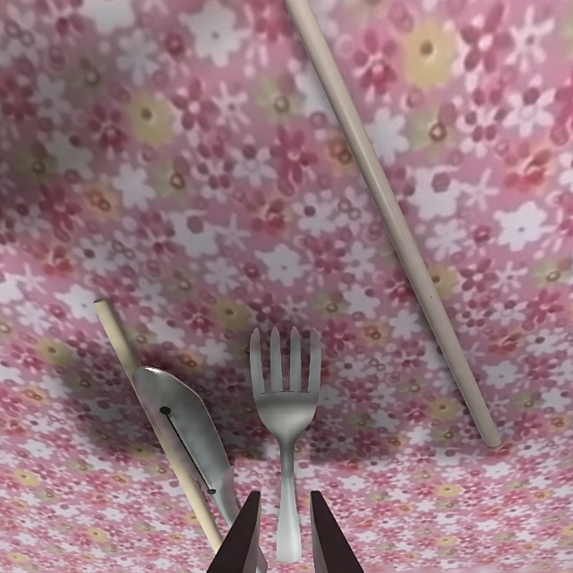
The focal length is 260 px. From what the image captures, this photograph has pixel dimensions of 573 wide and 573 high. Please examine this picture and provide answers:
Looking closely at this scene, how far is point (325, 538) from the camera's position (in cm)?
8.7

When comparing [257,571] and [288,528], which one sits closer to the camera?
[288,528]

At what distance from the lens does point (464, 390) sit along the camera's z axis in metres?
0.100

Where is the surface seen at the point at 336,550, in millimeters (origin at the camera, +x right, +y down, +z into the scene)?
(16, 85, 83)

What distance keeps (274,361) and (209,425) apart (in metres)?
0.043

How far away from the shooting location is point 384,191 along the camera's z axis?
0.070m

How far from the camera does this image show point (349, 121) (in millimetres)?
63

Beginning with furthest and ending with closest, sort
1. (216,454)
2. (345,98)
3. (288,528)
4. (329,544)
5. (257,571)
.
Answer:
(257,571), (288,528), (216,454), (329,544), (345,98)

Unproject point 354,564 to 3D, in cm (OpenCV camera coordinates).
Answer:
(2.1, 8.5, 7.9)

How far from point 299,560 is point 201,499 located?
90 mm

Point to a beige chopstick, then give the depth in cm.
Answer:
(368, 163), 6.7 cm

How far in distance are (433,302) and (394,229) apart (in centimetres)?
2.9

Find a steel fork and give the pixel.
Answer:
(292,406)

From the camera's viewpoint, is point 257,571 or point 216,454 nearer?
point 216,454

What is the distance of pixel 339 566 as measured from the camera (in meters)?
0.078

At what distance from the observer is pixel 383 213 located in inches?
2.87

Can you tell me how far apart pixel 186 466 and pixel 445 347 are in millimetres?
120

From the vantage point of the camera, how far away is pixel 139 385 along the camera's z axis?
0.092m

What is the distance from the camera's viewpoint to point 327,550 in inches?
3.27

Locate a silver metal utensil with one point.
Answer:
(176, 409)
